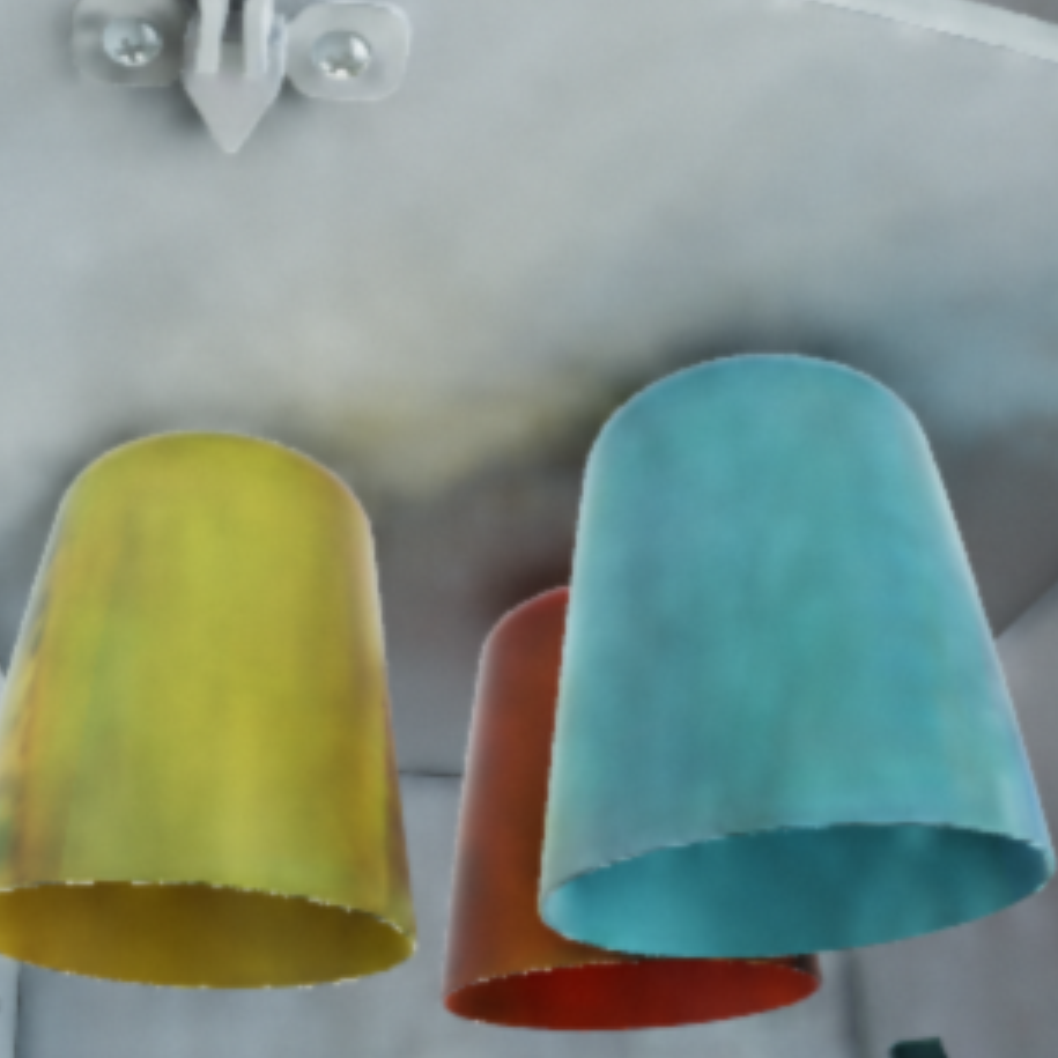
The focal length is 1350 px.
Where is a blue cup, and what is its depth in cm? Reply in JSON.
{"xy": [792, 761], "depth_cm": 16.8}
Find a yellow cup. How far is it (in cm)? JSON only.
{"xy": [209, 862], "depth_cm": 17.6}
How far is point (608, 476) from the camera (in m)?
0.207
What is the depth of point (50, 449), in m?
0.218
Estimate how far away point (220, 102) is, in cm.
14.5
